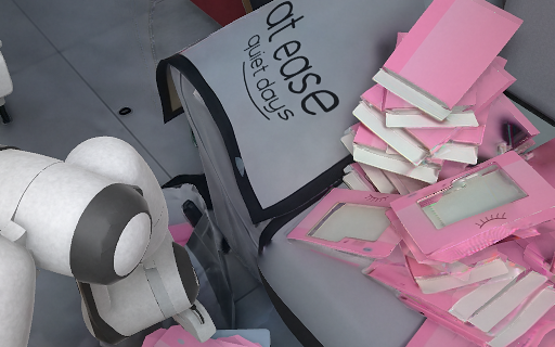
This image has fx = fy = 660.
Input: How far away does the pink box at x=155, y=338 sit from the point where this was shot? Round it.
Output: 4 ft
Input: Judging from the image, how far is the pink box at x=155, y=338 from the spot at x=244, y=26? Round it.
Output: 2 ft
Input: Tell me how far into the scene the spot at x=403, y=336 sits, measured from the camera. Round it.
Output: 4 ft
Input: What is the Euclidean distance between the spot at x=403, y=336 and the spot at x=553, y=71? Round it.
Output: 2 ft
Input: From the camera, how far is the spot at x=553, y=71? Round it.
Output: 4 ft
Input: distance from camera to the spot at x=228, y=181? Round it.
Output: 4 ft
